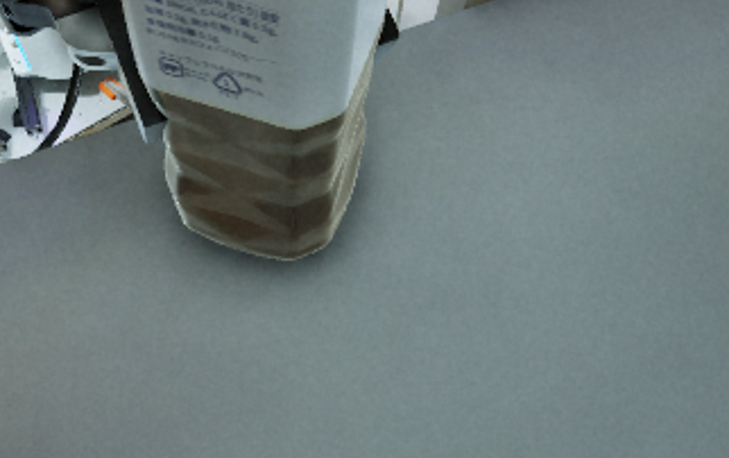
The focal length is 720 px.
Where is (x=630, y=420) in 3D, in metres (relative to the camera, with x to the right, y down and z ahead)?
(0.081, 0.059, 0.233)

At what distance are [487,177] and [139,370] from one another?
0.142 m

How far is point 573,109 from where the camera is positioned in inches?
11.48

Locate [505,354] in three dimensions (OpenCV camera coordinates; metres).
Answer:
(0.045, 0.040, 0.239)

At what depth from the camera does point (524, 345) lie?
0.791 feet

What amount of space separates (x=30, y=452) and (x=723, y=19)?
0.319 m

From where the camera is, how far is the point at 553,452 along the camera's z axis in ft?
0.739

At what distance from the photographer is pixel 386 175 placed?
26.8 centimetres

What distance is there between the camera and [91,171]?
0.257 meters

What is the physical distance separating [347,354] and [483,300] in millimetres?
50

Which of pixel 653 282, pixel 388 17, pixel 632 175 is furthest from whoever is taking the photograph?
pixel 632 175

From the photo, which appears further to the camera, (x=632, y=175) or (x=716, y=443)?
(x=632, y=175)

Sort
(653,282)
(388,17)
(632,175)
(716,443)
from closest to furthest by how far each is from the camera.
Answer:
(388,17) < (716,443) < (653,282) < (632,175)

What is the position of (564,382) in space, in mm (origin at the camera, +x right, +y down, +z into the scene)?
(63, 48, 236)

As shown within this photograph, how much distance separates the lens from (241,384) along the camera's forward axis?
0.225 metres

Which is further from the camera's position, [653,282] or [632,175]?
[632,175]

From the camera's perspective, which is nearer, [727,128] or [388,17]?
[388,17]

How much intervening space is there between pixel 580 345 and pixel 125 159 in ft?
0.565

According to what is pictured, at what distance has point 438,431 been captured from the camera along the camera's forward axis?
0.224m

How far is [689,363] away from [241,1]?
18.6 cm

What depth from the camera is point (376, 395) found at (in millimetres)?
228

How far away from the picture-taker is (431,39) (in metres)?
0.304

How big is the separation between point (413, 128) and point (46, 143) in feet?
0.763
